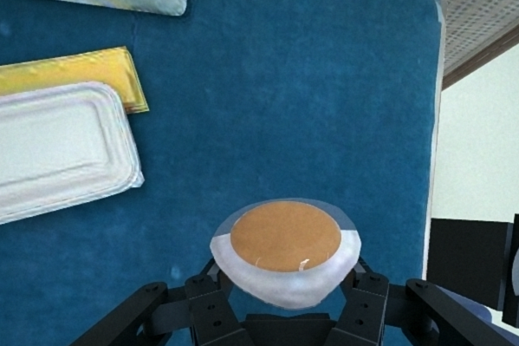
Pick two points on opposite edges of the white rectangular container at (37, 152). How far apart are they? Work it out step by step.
Physical size ≈ 12.8 cm
Endpoints: (25, 91), (50, 211)
Size in pixels = √((50 - 25)² + (211 - 91)²) = 123 px
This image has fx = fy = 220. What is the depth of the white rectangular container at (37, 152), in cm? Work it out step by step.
Depth = focal length × physical size / size in pixels = 220 × 12.8 / 123 = 22.9 cm
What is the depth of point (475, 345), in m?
0.065
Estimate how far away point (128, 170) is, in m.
0.243
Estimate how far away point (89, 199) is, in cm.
23.5
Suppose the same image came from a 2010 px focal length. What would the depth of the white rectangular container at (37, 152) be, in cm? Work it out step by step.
Depth = focal length × physical size / size in pixels = 2010 × 12.8 / 123 = 209.2 cm
